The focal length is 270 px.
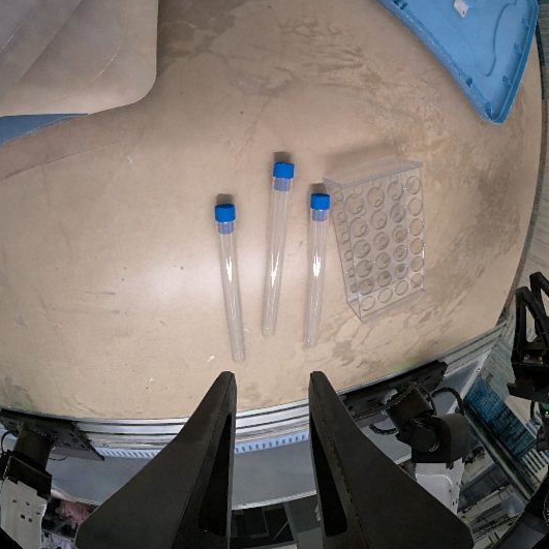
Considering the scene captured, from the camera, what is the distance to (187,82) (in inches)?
5.86

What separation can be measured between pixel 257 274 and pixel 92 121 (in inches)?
7.36

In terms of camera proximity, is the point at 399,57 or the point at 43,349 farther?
the point at 43,349

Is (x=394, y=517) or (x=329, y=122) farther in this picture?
(x=329, y=122)

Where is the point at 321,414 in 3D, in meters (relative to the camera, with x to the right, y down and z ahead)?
(0.013, 0.040, 0.070)

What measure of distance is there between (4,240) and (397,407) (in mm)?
520

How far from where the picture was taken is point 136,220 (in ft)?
0.619

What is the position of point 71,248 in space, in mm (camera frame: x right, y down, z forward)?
(-174, -18, 184)

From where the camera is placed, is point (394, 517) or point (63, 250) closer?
point (394, 517)

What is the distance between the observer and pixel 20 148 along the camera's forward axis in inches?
5.22

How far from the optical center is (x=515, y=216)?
282 millimetres

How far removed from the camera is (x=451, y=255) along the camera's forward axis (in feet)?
0.913

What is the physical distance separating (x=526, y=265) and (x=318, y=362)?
45.6cm

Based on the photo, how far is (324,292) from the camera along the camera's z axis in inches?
10.12

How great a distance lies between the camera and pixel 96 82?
6.9cm

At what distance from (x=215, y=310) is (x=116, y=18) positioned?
226 millimetres

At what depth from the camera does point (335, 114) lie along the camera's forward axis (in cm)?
18.1
